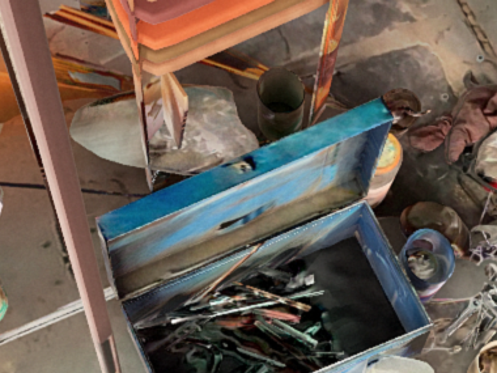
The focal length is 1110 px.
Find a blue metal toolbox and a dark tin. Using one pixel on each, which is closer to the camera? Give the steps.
Blue metal toolbox: at (190, 232), depth ≈ 207.8 cm
Dark tin: at (274, 118), depth ≈ 228.9 cm
Compare the depths: 207.8 < 228.9
Closer to the camera: blue metal toolbox
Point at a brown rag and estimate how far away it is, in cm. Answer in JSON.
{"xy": [488, 107], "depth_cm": 237.1}
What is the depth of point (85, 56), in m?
2.500
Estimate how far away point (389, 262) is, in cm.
216.5
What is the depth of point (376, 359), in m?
2.076
